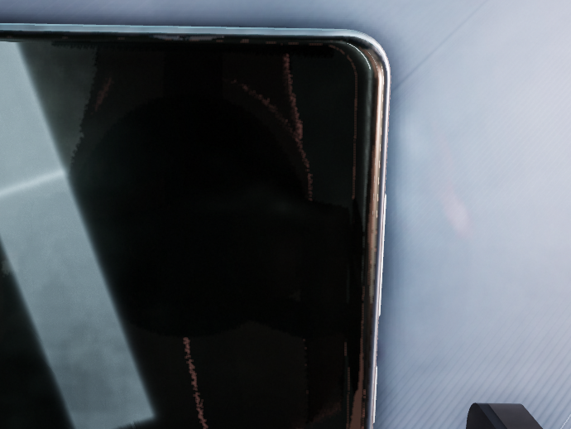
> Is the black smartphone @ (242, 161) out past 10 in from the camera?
nope
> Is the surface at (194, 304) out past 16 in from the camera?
nope
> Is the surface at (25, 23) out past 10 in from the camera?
nope
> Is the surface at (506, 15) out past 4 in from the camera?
yep
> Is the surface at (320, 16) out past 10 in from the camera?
nope
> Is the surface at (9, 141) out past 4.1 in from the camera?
yep
